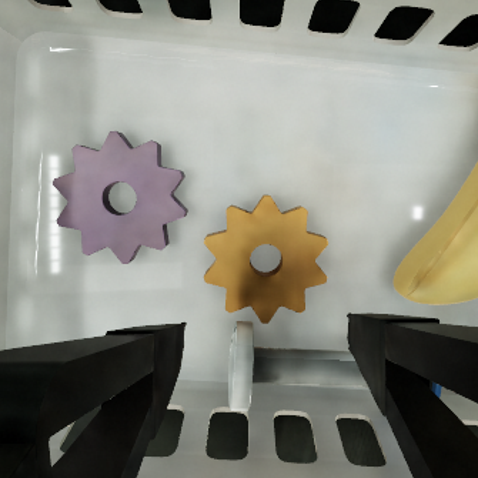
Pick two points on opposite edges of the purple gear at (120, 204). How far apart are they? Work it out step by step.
True size ~ 5.4 cm
Edge pixels: (115, 131), (125, 263)
Size in the image = sqrt((125 - 115)**2 + (263 - 131)**2) = 132 px
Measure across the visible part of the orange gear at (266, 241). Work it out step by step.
True size ~ 5.4 cm
Edge pixels: (266, 194), (266, 323)
Size in the image = 323 - 194 = 129 px
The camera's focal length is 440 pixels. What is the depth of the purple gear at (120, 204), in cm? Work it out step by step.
Depth = focal length * true size / size in the image = 440 * 5.4 / 132 = 18.0 cm
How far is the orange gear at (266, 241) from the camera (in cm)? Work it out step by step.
Depth = focal length * true size / size in the image = 440 * 5.4 / 129 = 18.4 cm
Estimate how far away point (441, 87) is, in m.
0.190
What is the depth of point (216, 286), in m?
0.192
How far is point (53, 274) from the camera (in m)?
0.188
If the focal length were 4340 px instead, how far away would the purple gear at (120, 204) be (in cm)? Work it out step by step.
Depth = focal length * true size / size in the image = 4340 * 5.4 / 132 = 177.5 cm
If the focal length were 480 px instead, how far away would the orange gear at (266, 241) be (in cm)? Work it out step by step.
Depth = focal length * true size / size in the image = 480 * 5.4 / 129 = 20.1 cm
